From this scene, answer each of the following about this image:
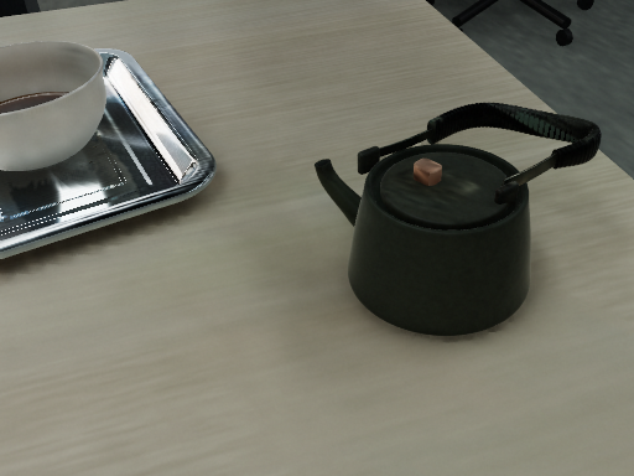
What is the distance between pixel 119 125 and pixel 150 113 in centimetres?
2.8

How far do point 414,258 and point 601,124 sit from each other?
179.1 cm

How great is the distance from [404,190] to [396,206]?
0.01 metres

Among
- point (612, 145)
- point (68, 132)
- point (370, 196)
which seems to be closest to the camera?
point (370, 196)

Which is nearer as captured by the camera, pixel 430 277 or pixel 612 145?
pixel 430 277

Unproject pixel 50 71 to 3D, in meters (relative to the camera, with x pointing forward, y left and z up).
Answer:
(0.513, 0.201, 0.125)

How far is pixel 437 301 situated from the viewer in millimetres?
320

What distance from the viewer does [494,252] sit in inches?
12.23

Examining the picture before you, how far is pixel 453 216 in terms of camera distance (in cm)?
31.1

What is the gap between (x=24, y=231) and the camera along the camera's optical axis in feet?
1.36

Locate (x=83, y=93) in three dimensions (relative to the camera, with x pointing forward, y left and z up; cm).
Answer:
(43.9, 15.1, 9.3)

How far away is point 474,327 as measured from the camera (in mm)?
328

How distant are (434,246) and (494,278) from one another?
0.04 meters

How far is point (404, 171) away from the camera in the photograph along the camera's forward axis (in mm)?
341

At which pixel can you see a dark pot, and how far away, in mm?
[395,270], 321 mm

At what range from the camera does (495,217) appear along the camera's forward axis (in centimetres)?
31.4

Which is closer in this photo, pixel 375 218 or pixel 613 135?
pixel 375 218

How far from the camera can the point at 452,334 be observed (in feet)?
1.08
